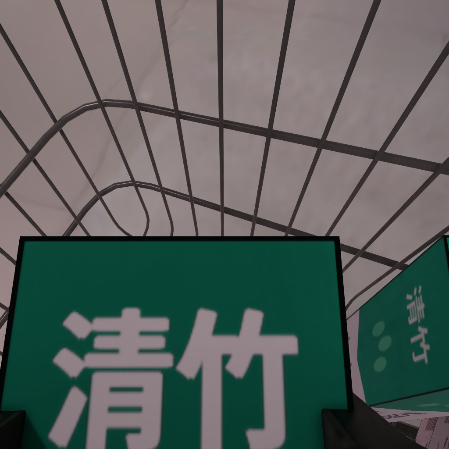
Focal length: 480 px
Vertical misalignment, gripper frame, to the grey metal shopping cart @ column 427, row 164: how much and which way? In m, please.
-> 0.018 meters up
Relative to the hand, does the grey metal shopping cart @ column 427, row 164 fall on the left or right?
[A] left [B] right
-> [B]
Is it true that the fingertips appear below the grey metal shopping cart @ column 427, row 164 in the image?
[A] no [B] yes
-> [B]
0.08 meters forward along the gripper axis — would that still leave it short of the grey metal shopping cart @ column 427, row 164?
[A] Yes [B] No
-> [A]
